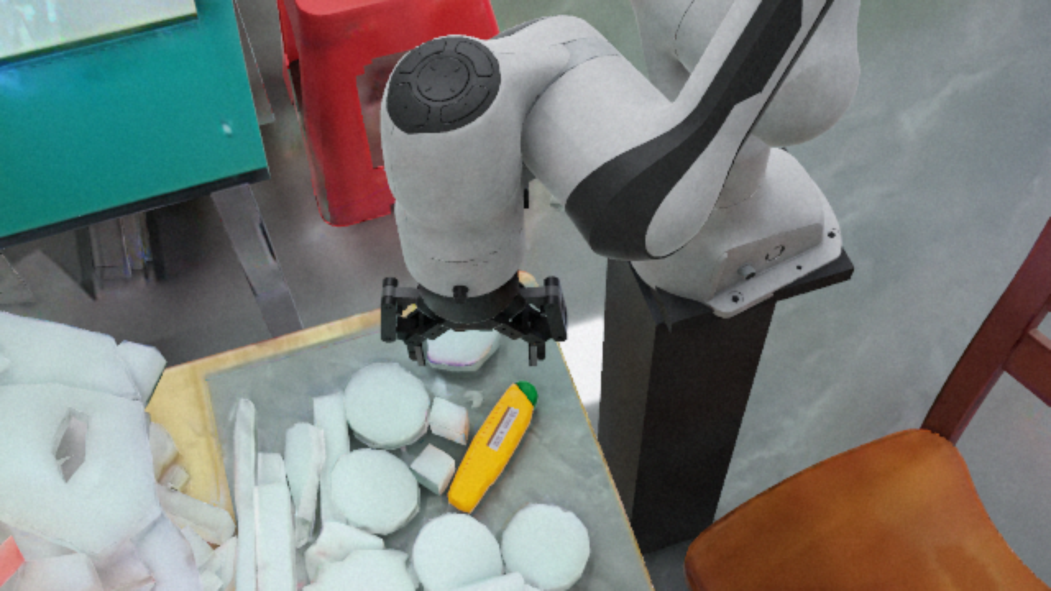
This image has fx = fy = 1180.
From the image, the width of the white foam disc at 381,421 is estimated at 81 millimeters.
